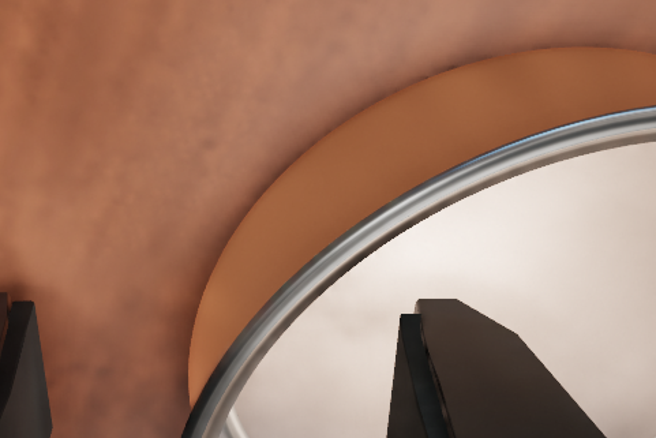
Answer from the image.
> With a tolerance of 2 cm, is the gripper pointed at the spot at [520, 254]?
no
> With a tolerance of 3 cm, is the gripper pointed at the spot at [278, 373]?
yes
> With a tolerance of 2 cm, is the gripper pointed at the spot at [424, 40]?
no
> What's the remaining forward stroke to the spot at [278, 373]? Use a full sentence.
The along-axis distance from the fingertips to the spot at [278, 373] works out to 0.9 cm.
